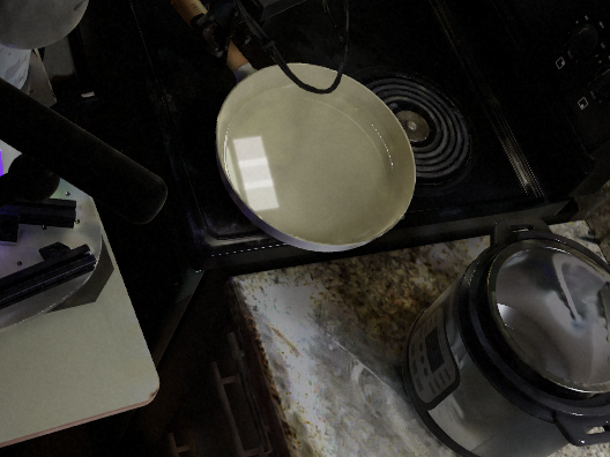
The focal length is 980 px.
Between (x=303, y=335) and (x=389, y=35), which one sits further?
(x=389, y=35)

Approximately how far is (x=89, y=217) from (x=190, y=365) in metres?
0.483

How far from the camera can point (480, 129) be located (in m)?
1.532

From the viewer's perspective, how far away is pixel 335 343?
1.308 meters

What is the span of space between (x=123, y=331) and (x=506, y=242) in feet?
1.586

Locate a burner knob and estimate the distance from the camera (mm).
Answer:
(601, 84), 1340 mm

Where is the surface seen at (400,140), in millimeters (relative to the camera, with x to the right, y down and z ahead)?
(136, -126, 1392)

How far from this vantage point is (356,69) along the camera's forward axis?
1.513 metres

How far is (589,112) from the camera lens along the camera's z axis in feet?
4.502

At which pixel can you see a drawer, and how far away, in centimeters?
(177, 454), 167.0 centimeters

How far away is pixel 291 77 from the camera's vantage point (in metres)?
1.129

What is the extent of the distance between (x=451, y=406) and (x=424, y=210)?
0.307 metres

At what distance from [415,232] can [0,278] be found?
0.601m

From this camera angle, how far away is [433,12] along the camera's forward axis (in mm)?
1638

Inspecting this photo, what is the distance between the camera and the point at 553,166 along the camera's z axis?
4.940 ft

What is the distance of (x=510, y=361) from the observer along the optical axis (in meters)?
1.159

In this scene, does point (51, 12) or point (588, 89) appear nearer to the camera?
point (51, 12)

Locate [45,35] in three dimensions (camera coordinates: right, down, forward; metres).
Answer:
(-0.225, -0.168, 0.842)

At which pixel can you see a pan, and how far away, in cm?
(322,166), 135.6 cm

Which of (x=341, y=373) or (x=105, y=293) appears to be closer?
(x=105, y=293)
